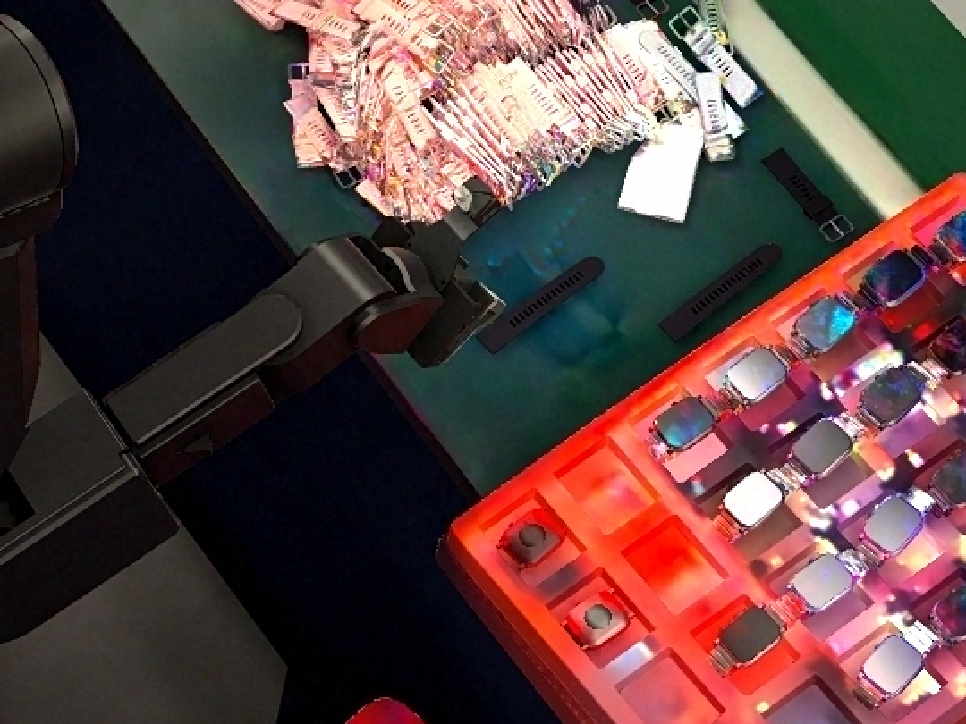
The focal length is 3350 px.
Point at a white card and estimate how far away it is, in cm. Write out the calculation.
Pixel: (664, 197)
Edges: (631, 160), (695, 176)
Apparent span = √((695 - 631)² + (176 - 160)²) = 66 px
True span ≈ 5.4 cm
Depth = focal length · true span / apparent span = 3350 · 5.4 / 66 = 274.1 cm
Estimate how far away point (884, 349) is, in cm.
257.6
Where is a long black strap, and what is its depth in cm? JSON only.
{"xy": [496, 338], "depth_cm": 263.3}
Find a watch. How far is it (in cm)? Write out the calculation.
Pixel: (825, 444)
Edges: (788, 480), (853, 416)
Apparent span = √((853 - 788)² + (480 - 416)²) = 91 px
True span ≈ 7.1 cm
Depth = focal length · true span / apparent span = 3350 · 7.1 / 91 = 261.4 cm
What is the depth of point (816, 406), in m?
2.551
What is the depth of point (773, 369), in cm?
254.6
